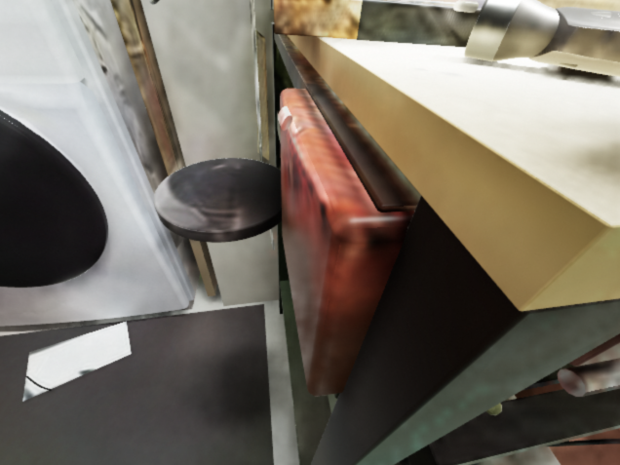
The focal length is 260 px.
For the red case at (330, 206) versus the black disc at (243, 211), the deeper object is the black disc.
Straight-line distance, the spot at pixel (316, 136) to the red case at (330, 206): 1.9 inches.
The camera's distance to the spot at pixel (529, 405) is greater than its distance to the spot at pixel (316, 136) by 1.8 inches.
